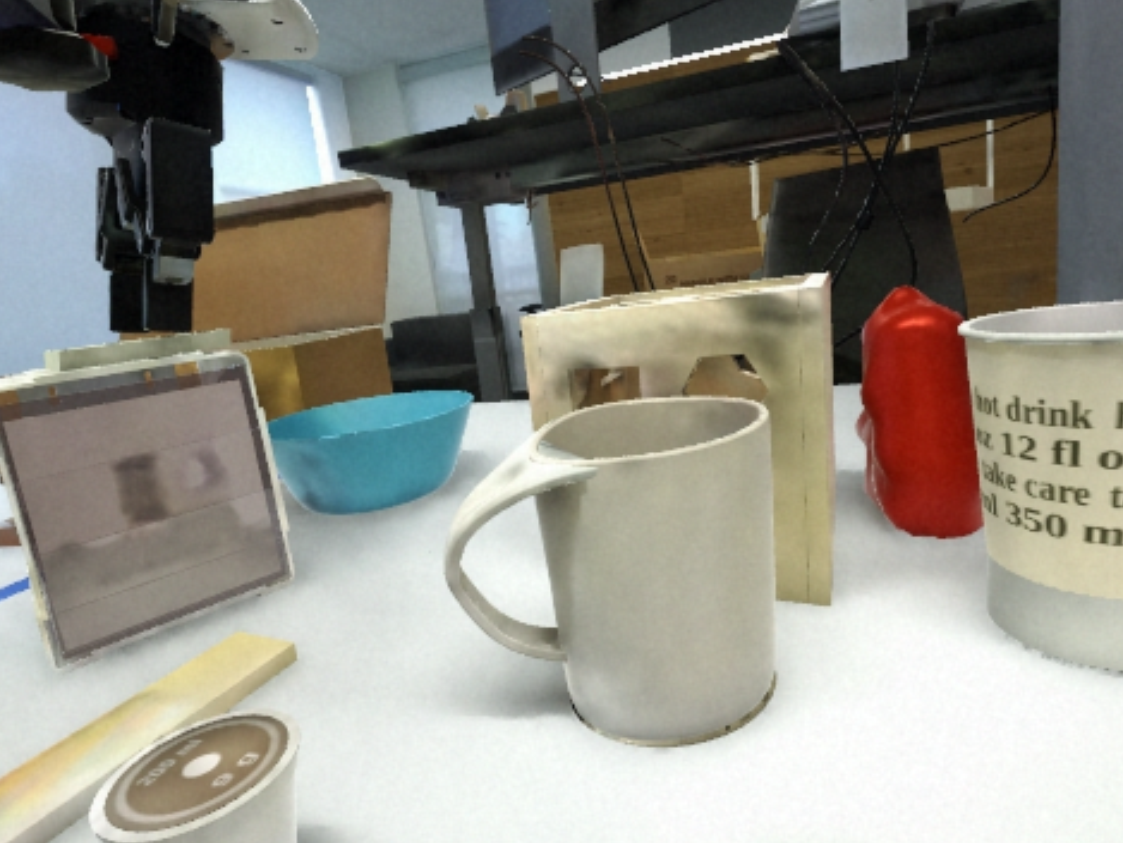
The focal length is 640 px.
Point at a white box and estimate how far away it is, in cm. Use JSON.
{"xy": [171, 506], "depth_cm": 32.5}
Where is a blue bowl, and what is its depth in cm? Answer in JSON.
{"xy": [336, 441], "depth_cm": 44.9}
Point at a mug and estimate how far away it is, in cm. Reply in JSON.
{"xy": [702, 664], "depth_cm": 20.7}
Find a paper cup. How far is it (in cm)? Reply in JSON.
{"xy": [1071, 575], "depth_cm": 22.3}
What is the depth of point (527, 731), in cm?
22.9
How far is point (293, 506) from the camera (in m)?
0.53
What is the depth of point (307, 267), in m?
0.86
